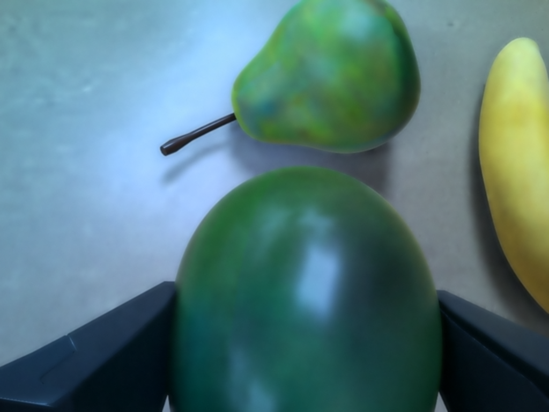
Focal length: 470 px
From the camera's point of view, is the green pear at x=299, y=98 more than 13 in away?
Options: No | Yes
No
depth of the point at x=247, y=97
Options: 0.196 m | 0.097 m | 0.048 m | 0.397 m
0.196 m
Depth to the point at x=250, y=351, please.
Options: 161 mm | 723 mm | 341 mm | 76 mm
76 mm
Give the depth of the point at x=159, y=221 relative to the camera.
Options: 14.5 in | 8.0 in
8.0 in
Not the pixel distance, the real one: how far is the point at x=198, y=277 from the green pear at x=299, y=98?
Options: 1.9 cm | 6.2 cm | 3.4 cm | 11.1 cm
11.1 cm
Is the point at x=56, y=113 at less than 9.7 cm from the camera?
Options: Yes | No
No
